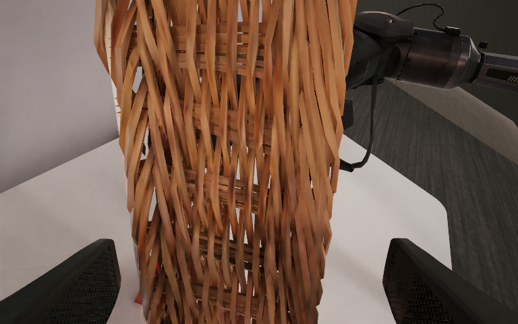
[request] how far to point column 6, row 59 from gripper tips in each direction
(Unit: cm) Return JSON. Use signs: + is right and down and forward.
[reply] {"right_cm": -25.6, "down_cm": -5.5, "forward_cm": 24.8}
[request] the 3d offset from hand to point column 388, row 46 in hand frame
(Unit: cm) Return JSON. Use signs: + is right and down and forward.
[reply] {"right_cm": 13.7, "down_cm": -6.8, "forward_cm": 25.9}
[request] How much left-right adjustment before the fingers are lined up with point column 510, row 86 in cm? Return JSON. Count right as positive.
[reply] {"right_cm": 26.0}
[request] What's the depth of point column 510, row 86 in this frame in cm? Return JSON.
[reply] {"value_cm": 32.6}
